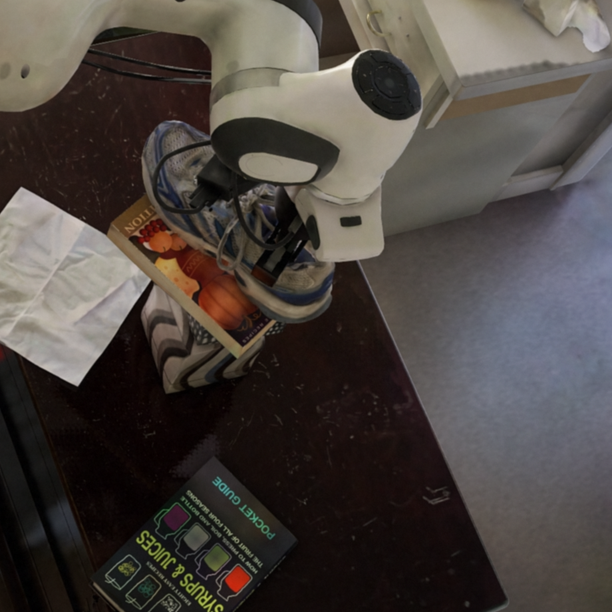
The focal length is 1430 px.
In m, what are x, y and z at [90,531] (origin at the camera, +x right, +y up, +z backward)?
(-0.260, -0.272, -1.723)

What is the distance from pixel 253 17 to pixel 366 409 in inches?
30.09

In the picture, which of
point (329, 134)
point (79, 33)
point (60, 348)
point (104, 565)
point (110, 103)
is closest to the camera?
point (79, 33)

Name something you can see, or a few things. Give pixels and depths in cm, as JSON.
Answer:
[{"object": "black book", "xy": [165, 591], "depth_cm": 169.0}]

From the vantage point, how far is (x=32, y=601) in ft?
7.561

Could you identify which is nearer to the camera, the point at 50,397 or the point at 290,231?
the point at 290,231

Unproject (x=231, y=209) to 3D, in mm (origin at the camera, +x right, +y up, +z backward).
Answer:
(-81, 104, -1535)

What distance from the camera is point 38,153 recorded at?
6.243 feet

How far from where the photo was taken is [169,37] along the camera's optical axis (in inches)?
79.99

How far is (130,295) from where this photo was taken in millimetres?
1853

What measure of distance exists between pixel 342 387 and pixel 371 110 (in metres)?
0.746

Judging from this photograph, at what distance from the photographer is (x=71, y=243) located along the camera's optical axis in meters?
1.863

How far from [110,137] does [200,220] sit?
44.5cm

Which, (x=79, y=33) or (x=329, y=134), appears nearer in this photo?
(x=79, y=33)

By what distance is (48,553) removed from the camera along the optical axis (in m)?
2.038

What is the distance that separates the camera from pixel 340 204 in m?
1.313

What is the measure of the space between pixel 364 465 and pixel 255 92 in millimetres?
763

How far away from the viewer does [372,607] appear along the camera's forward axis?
1781 millimetres
